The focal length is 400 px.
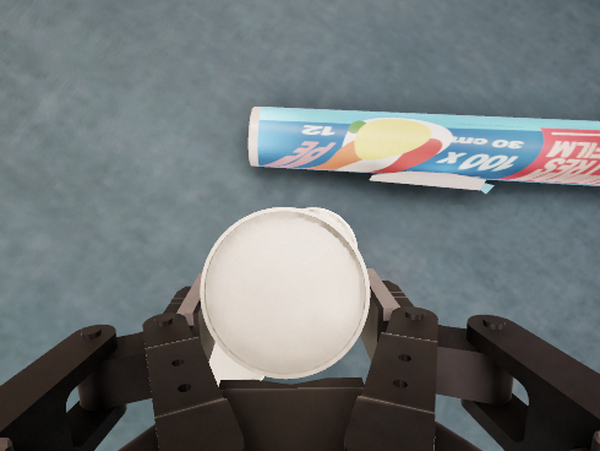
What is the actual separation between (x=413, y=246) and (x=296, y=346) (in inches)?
8.65

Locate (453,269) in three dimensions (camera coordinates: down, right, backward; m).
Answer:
(0.034, 0.118, -0.322)

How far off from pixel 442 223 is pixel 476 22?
0.17m

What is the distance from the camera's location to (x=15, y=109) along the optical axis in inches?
13.15

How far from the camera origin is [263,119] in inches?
11.30

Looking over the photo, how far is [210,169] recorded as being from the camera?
32.9cm

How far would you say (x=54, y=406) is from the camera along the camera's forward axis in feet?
0.27

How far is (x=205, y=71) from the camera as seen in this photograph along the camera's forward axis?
33.7 centimetres

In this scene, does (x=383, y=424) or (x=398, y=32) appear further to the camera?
(x=398, y=32)

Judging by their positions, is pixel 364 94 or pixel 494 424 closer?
pixel 494 424

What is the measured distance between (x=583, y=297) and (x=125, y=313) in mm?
358

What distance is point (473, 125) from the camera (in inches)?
11.32

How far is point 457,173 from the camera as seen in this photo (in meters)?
0.30

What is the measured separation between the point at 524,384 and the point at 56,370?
10.3cm

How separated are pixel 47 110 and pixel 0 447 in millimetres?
350

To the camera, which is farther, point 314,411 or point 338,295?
point 338,295

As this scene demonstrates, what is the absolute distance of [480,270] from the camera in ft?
1.06

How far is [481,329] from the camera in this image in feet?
0.34

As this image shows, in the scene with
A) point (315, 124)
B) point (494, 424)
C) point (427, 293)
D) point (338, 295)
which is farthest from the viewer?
point (427, 293)

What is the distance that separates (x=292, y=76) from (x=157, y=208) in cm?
15.9

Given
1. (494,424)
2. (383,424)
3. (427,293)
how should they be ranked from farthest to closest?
(427,293), (494,424), (383,424)

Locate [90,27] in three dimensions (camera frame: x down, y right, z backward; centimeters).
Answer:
(-17.7, -18.9, -34.0)

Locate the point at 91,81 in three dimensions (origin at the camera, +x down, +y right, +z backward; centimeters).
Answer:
(-12.7, -18.5, -33.6)
